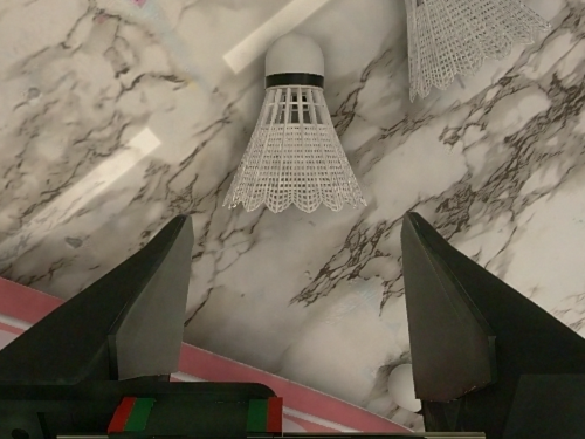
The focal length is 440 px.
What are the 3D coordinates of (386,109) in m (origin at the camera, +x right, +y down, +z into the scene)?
(0.049, -0.058, 0.229)

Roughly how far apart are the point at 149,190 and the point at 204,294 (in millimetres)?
64

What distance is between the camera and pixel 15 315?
0.590 feet

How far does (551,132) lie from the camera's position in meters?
0.258

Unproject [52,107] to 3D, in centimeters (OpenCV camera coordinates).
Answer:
(-10.5, -4.9, 19.2)

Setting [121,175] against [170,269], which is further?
[121,175]

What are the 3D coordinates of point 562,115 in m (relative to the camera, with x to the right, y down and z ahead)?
(0.157, -0.061, 0.256)

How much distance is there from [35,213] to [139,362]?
129mm

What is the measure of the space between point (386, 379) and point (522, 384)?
0.706 feet

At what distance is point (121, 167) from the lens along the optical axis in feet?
0.682

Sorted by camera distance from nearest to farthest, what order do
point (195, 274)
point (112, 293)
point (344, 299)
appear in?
point (112, 293) < point (195, 274) < point (344, 299)

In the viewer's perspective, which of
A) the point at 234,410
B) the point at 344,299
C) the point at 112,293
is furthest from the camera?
the point at 344,299

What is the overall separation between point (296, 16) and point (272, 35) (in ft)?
0.047

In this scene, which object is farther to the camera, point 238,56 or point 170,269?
point 238,56

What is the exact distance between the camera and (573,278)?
30.3cm

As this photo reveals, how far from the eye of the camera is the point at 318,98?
0.191 metres

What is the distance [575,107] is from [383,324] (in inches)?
6.74

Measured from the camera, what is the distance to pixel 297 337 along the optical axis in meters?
0.265

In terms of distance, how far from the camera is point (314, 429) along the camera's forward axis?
0.812 feet

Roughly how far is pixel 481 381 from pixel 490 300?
20 mm

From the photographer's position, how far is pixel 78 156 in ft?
0.662

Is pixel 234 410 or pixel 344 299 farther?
pixel 344 299

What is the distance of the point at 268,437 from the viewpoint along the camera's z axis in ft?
0.251
